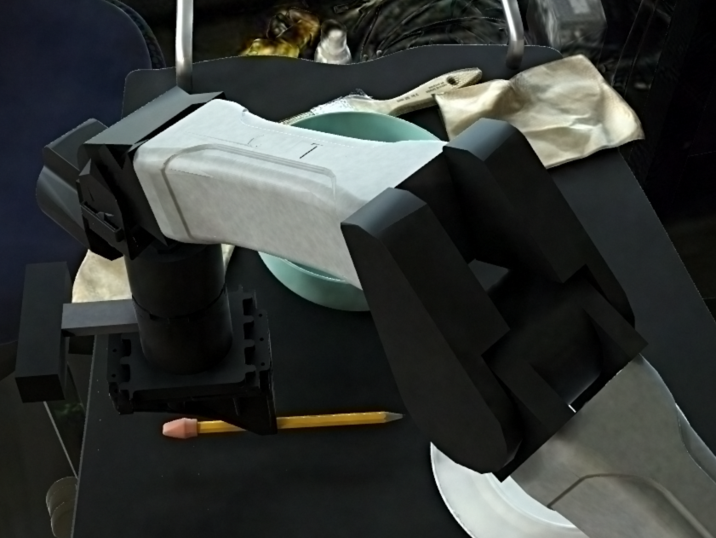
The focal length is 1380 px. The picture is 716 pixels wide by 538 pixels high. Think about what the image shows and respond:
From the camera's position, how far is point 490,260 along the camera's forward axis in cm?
61.7

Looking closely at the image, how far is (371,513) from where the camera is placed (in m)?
0.934

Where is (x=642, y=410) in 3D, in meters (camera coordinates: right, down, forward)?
(0.119, 0.059, 0.579)

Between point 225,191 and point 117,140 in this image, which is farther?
point 117,140

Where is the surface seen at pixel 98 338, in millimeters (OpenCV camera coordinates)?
(-189, 51, 1012)

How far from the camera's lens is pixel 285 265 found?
0.982 meters

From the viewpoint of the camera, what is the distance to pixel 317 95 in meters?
1.185

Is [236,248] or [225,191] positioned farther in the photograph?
[236,248]

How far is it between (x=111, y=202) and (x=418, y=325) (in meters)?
0.236

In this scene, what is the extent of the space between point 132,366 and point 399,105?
407mm

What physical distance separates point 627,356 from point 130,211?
288mm

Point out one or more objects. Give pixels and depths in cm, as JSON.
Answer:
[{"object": "yellow pencil", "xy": [356, 417], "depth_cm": 94.7}]

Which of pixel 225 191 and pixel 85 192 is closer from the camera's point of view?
pixel 225 191

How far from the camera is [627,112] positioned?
1170 mm

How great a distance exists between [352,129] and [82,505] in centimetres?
35.9

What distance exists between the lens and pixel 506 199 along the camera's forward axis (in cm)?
58.4

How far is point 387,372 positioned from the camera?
100.8cm

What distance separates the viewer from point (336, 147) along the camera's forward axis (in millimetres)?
634
